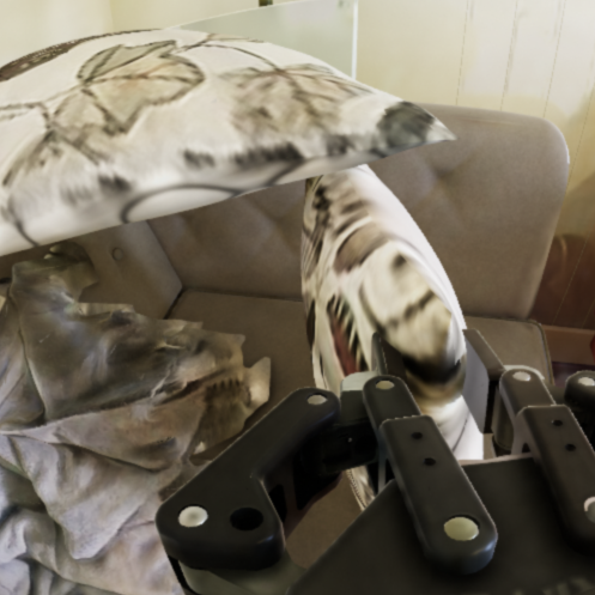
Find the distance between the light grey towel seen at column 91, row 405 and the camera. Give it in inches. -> approximately 14.6 in
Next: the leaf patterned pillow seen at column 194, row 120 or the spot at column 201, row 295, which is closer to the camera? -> the leaf patterned pillow seen at column 194, row 120
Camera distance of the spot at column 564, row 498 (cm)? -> approximately 6.7 cm
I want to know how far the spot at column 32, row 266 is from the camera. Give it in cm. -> approximately 45.5 cm
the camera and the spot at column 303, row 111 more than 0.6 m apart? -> nope
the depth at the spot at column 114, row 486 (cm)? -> approximately 39.4 cm
